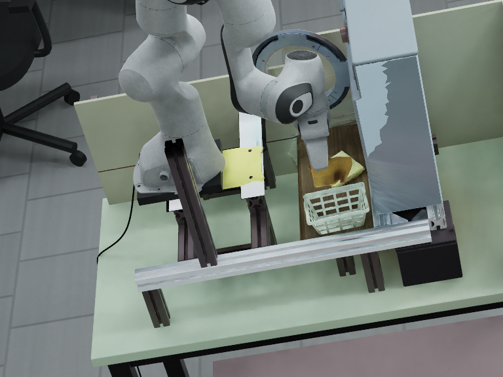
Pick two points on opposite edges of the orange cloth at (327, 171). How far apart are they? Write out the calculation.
Physical span: about 9.2 cm
Opposite edges: (311, 174), (350, 168)
Apparent span = sqrt((350 - 311)^2 + (174 - 168)^2) = 39 px
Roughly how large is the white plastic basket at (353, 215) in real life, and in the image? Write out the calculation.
Physical span: about 14.7 cm
Opposite edges: (306, 215), (367, 202)
Apparent span = sqrt((367 - 306)^2 + (215 - 202)^2) = 62 px
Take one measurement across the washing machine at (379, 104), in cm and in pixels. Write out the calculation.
Physical span: about 15.5 cm
Opposite edges: (354, 108), (424, 97)
Apparent span = sqrt((424 - 354)^2 + (108 - 97)^2) = 71 px
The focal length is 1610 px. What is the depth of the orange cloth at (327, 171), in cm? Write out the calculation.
Distance = focal length * physical span / apparent span = 1610 * 9.2 / 39 = 379.8 cm
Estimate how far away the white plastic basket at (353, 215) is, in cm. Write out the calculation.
Distance = focal length * physical span / apparent span = 1610 * 14.7 / 62 = 381.7 cm
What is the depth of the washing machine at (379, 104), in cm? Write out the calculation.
Distance = focal length * physical span / apparent span = 1610 * 15.5 / 71 = 351.5 cm
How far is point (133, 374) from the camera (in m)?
3.892
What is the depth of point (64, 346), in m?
4.914
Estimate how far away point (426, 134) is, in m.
3.559
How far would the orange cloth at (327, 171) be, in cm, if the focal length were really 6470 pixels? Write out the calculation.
Distance = focal length * physical span / apparent span = 6470 * 9.2 / 39 = 1526.3 cm
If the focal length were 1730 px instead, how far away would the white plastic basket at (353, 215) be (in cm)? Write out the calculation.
Distance = focal length * physical span / apparent span = 1730 * 14.7 / 62 = 410.2 cm
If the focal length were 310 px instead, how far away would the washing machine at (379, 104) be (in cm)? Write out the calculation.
Distance = focal length * physical span / apparent span = 310 * 15.5 / 71 = 67.7 cm
